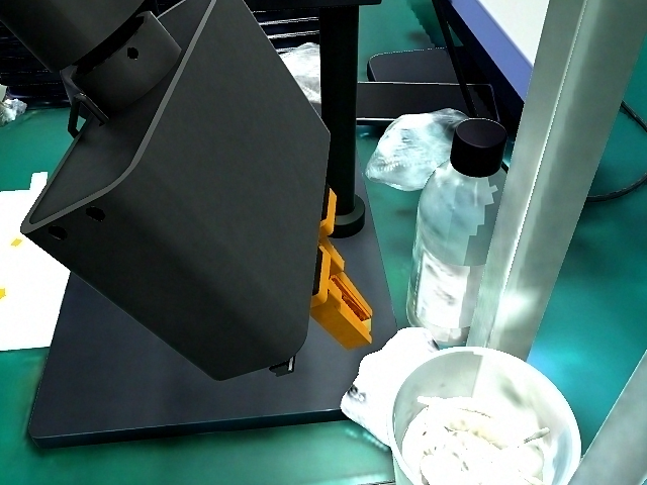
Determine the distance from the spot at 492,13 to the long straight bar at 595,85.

approximately 16.1 in

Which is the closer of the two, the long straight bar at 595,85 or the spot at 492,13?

the long straight bar at 595,85

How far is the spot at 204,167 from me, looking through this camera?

approximately 7.5 in

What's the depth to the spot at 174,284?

approximately 7.3 in

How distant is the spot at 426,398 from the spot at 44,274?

approximately 14.2 in

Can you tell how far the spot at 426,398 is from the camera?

approximately 14.9 in

